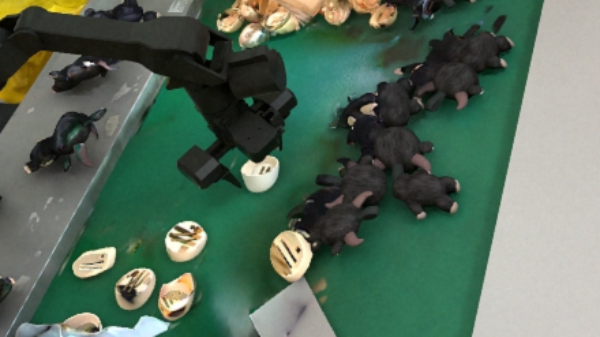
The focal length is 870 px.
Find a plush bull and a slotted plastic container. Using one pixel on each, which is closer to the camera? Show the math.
Plush bull: pixel (336, 233), depth ≈ 113.6 cm
Slotted plastic container: pixel (257, 180), depth ≈ 127.5 cm
Depths: 113.6 < 127.5
Closer: plush bull
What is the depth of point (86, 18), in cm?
108.4
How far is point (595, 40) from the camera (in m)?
1.281
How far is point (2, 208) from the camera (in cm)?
136.6
